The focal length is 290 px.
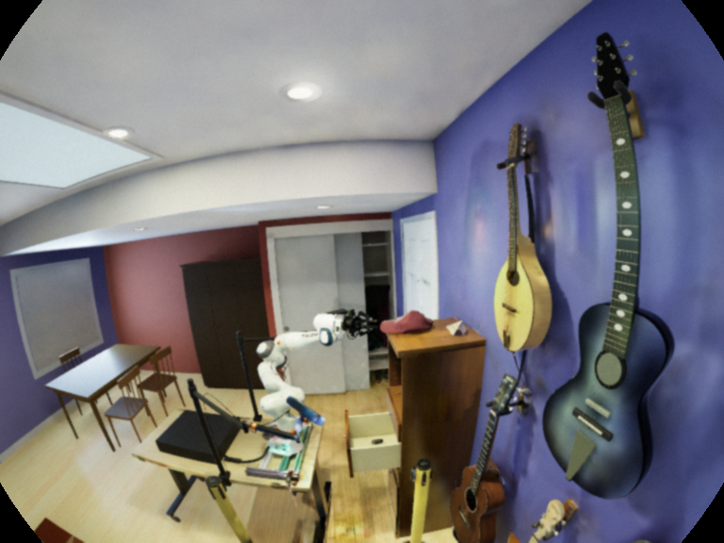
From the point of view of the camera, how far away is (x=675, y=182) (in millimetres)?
292

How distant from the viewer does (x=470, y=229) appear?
129.2cm

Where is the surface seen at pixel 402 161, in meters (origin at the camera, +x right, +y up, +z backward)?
(0.243, 0.665, -1.653)

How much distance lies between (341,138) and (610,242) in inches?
57.31

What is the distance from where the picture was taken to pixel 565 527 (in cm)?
48.1

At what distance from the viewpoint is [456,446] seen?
125.1 centimetres

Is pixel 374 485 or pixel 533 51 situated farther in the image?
pixel 374 485

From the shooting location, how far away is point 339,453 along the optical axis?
2313mm

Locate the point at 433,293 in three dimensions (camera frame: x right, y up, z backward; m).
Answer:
(0.495, -0.154, -1.962)

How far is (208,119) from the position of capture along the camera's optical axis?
1.035 metres

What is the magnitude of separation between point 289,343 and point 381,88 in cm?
138.5

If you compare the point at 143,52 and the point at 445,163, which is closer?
the point at 143,52

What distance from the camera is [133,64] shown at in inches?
19.64

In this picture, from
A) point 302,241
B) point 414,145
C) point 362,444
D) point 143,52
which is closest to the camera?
point 143,52

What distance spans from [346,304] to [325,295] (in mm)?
270

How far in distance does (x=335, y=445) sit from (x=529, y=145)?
2.796 metres

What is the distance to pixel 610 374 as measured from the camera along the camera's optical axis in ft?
1.230
